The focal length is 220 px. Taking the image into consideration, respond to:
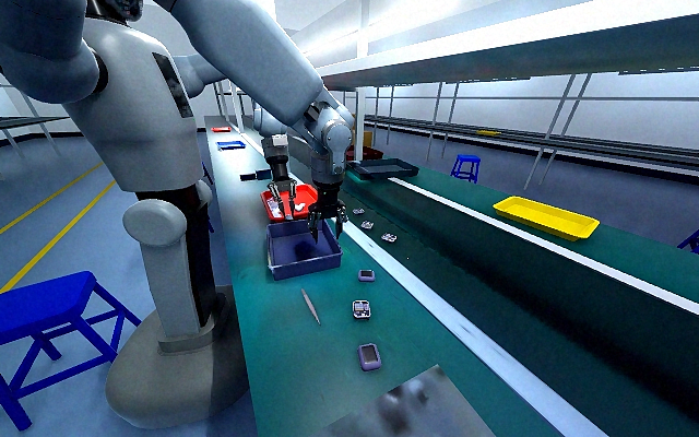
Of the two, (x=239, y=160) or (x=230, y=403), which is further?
(x=239, y=160)

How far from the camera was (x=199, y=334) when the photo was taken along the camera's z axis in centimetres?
86.7

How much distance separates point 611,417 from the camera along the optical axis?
0.341m

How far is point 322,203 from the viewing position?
1.673 feet

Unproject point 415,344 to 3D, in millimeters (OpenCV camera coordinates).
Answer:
(132, 252, 439)

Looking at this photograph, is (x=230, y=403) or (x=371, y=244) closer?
(x=371, y=244)

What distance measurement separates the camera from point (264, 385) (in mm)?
372

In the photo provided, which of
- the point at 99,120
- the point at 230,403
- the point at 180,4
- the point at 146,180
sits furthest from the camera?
the point at 230,403

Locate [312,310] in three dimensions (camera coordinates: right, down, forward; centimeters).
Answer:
(-8.2, 20.8, 49.6)

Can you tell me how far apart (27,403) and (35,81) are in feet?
4.806

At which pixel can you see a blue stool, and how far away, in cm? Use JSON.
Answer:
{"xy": [20, 319], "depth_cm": 78.4}

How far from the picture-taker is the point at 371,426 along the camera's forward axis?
0.326 metres

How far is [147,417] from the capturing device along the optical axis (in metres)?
0.772

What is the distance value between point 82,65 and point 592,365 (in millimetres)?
1029

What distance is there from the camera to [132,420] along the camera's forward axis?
77.7 cm

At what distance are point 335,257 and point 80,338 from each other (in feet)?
5.345

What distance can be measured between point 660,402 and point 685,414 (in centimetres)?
2.6

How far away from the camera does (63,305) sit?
840 millimetres
